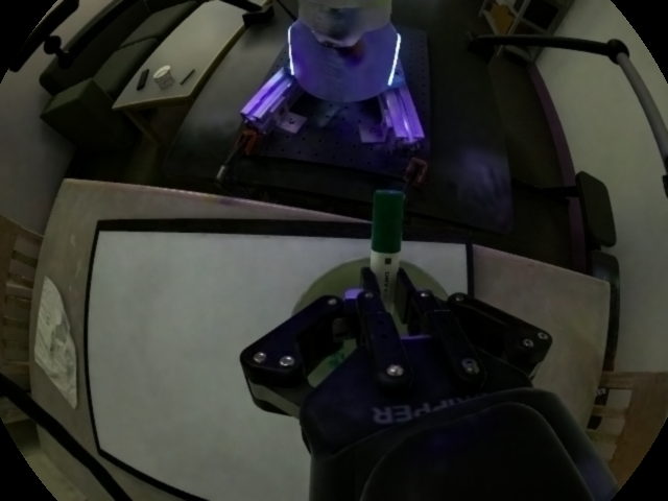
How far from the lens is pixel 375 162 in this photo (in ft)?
1.138

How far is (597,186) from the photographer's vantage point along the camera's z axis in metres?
0.692

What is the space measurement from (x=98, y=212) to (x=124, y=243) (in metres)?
0.131

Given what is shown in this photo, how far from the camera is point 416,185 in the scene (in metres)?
0.338

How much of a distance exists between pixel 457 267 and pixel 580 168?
1647 mm

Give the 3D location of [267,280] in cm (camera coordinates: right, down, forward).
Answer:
(-7.6, 3.4, 28.6)

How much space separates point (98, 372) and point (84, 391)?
3.93 inches

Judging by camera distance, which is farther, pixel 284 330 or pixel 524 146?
pixel 524 146

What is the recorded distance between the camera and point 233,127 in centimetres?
38.2

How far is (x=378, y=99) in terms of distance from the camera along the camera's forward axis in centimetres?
37.2

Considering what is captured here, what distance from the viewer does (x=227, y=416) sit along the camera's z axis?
0.814ft

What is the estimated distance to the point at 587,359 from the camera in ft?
0.850

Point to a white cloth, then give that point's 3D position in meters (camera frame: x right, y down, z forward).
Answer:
[58,336], at (-0.531, 0.166, 0.269)

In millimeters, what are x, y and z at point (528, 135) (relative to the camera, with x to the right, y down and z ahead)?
(1287, -763, 1237)

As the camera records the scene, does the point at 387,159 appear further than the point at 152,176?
No

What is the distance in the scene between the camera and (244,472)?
22.9cm

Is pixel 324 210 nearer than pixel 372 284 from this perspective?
No

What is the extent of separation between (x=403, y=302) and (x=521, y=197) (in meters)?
1.440
